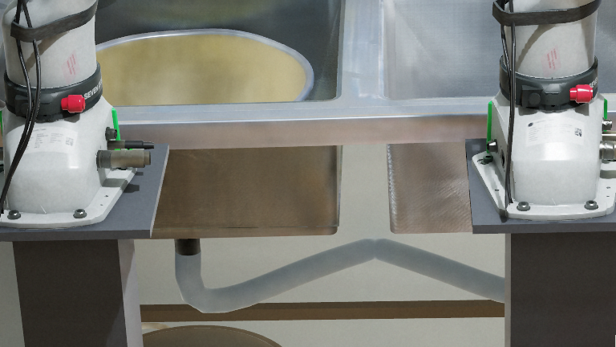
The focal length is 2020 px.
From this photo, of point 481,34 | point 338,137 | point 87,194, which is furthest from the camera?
point 481,34

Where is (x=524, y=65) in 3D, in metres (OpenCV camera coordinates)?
(0.259, -0.129, 2.409)

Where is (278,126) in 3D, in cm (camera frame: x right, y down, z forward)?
(-3.9, -6.2, 267.1)

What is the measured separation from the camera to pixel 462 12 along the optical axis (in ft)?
10.178

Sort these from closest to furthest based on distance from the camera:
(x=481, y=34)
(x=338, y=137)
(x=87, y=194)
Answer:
(x=87, y=194) < (x=338, y=137) < (x=481, y=34)

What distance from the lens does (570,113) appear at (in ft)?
7.896

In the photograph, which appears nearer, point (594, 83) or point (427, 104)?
point (594, 83)

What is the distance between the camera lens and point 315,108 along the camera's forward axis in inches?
106.88

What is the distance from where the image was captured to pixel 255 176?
279.6 cm

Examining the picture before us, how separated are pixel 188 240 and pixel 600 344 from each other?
77.3 centimetres

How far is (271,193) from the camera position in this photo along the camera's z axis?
280.8 cm

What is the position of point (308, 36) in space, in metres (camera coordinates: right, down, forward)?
(0.001, -0.212, 3.131)

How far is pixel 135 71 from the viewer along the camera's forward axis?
10.235 ft

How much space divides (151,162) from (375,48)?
0.473 meters

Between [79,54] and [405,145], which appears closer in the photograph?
[79,54]

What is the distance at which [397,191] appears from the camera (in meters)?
2.798

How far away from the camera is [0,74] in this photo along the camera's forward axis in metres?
2.912

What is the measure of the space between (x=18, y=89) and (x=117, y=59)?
0.667 m

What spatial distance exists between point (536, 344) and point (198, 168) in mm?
565

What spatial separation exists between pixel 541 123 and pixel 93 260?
0.572 meters

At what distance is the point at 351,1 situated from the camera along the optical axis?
3.058m

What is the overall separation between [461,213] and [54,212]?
649mm

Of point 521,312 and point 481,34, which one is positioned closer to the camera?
point 521,312
